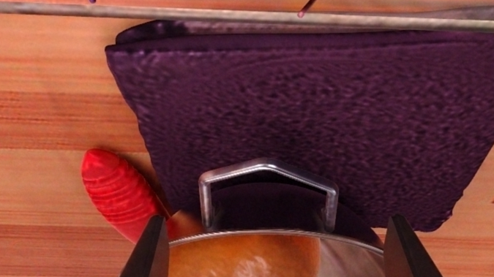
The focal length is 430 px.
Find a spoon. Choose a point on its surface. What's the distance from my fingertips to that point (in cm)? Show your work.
Where the fingertips would meet: pixel (276, 233), depth ≈ 9.6 cm
Spoon: pixel (137, 199), depth ≈ 16.4 cm
Ahead = object depth - fingertip depth = 16.4 - 9.6 = 6.8 cm
Right of the fingertips ≈ -5.0 cm
Down from the fingertips ≈ 1.1 cm
Straight-line distance = sqrt(ahead^2 + right^2 + down^2) = sqrt(6.8^2 + (-5.0)^2 + 1.1^2) = 8.5 cm
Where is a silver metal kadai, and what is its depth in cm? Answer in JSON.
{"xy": [356, 270], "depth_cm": 17.6}
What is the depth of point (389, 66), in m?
0.111
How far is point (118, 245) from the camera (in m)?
0.217
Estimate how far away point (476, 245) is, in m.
0.214
